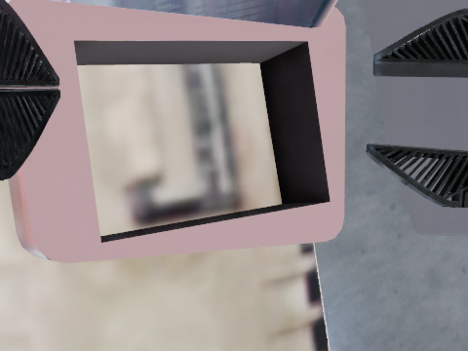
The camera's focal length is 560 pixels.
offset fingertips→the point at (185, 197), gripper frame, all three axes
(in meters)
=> right by 0.040, down by 0.056, forward by 0.092
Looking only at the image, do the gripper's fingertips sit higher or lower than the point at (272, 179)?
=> higher
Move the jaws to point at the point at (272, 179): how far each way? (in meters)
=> right by 0.083, down by 0.052
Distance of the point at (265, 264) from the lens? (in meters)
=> 0.308
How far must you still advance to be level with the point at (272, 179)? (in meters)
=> 0.128
